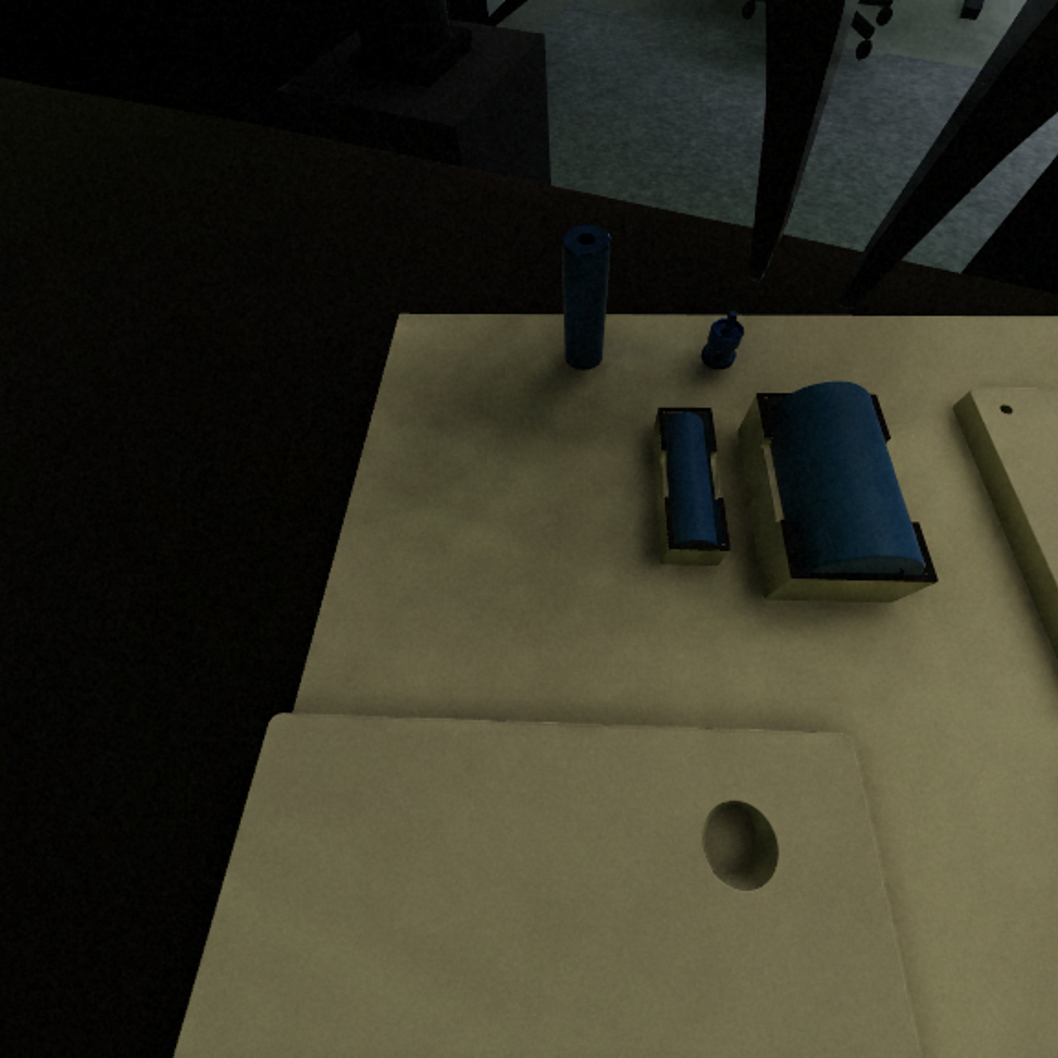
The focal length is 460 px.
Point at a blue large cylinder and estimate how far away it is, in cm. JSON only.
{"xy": [864, 524], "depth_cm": 12.0}
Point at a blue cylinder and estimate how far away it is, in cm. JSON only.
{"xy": [592, 250], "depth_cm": 14.3}
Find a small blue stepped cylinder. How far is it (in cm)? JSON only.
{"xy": [720, 331], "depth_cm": 17.6}
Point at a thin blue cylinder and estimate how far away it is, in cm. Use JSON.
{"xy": [684, 506], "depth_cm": 14.4}
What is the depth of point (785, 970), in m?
0.096
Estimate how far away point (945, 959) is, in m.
0.107
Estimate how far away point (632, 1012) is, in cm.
9.4
